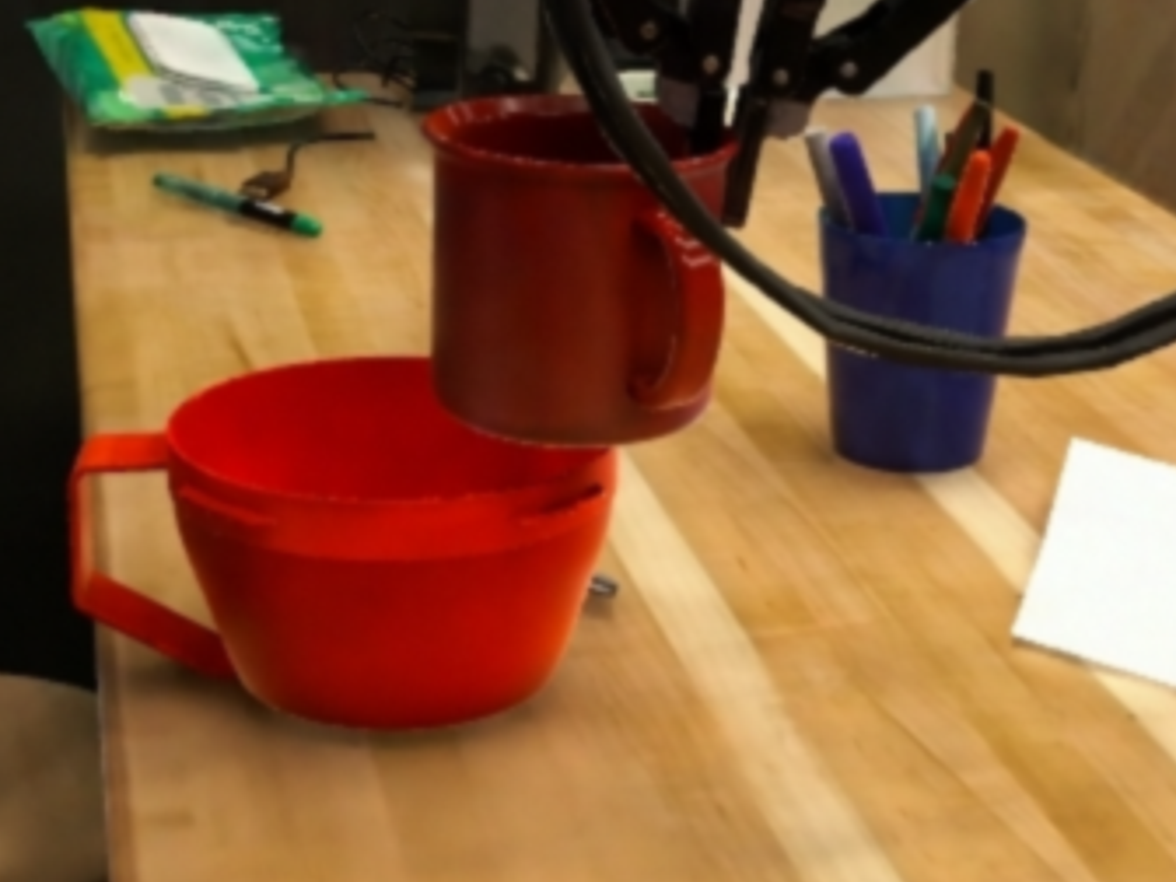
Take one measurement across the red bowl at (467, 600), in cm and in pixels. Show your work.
Real size ≈ 14.3 cm
Edge pixels: (145, 434), (570, 638)
Apparent size = √((570 - 145)² + (638 - 434)²) = 471 px
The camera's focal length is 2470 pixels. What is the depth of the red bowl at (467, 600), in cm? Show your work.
Distance = focal length × real size / apparent size = 2470 × 14.3 / 471 = 75.0 cm
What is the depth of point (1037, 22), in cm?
215.0
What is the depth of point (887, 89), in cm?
163.8
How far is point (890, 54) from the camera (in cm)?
67.2
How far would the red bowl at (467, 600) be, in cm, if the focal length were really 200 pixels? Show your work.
Distance = focal length × real size / apparent size = 200 × 14.3 / 471 = 6.1 cm
